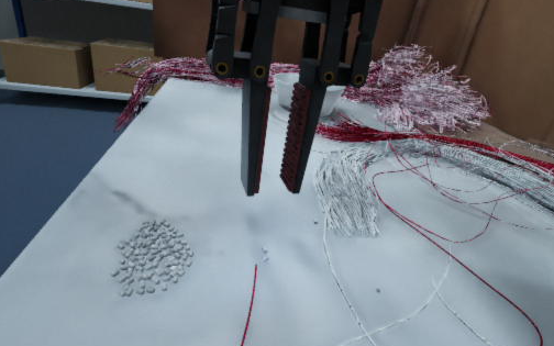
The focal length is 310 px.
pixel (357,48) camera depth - 17.0 cm
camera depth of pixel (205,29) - 77.6 cm
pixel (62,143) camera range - 157.0 cm
